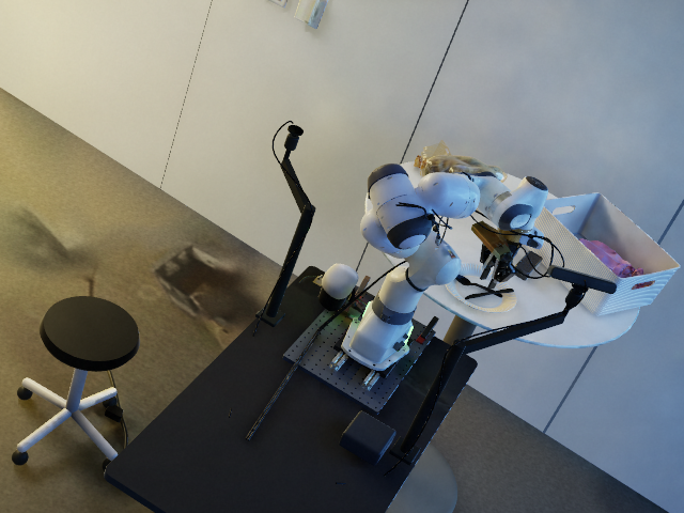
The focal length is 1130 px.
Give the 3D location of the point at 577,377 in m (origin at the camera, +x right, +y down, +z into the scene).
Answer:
(0.924, 0.476, 4.444)

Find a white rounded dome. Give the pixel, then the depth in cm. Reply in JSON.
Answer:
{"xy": [344, 282], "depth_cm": 327.3}

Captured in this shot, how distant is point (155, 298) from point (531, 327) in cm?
206.5

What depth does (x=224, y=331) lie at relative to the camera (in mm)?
4493

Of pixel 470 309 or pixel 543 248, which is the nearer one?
pixel 470 309

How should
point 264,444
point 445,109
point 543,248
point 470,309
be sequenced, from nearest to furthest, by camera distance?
1. point 264,444
2. point 470,309
3. point 543,248
4. point 445,109

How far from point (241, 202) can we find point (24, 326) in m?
1.165

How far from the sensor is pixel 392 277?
10.192 ft

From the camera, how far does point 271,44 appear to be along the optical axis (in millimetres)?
4508

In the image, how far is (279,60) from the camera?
4521 millimetres

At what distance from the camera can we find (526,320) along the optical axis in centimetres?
326.6

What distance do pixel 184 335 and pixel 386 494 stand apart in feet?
5.732

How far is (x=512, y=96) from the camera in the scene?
13.454 ft

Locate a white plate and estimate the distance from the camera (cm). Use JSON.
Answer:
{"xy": [511, 300], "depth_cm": 329.0}

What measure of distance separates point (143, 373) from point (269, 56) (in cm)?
136.9

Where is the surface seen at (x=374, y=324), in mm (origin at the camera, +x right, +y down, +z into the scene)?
(91, 189, 3143)

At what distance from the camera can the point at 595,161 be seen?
4.047 m

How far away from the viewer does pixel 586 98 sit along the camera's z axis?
3.970 m

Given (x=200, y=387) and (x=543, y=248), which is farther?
(x=543, y=248)
